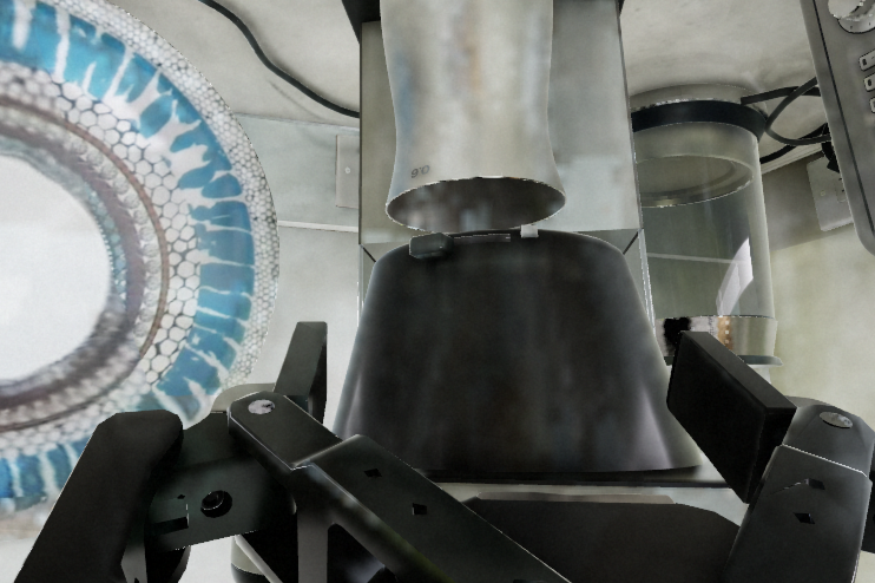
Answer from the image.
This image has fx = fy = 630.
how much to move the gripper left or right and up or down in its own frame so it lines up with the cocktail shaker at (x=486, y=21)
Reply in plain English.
To line the gripper up with the cocktail shaker at (x=486, y=21) in its own frame, it should move 18 mm to the right and 86 mm up.
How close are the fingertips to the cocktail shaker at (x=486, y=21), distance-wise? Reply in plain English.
The fingertips are 158 mm from the cocktail shaker at (x=486, y=21).
